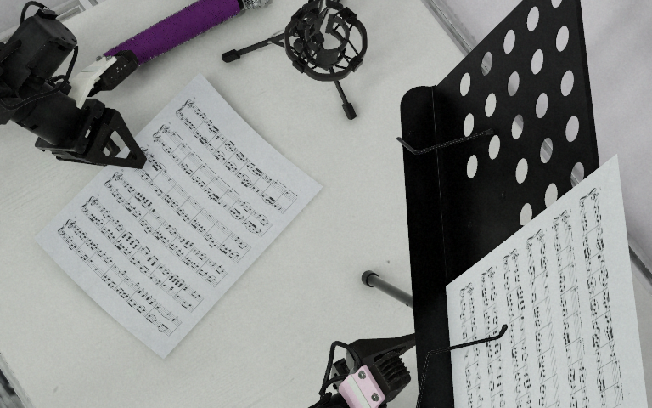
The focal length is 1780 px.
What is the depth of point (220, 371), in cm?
206.9
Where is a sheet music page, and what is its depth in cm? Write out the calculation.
Position in the image: (161, 249)
Endpoints: (95, 301), (254, 130)
Apparent span = sqrt((254 - 95)^2 + (301 - 130)^2) = 233 px
Physical span: about 29.5 cm
Distance from the camera = focal length * physical span / apparent span = 1780 * 29.5 / 233 = 225.4 cm
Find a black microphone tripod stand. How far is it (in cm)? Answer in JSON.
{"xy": [312, 31], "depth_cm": 206.9}
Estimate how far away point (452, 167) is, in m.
1.674
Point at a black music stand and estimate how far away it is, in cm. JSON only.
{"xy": [446, 208], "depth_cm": 167.6}
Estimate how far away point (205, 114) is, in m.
2.175
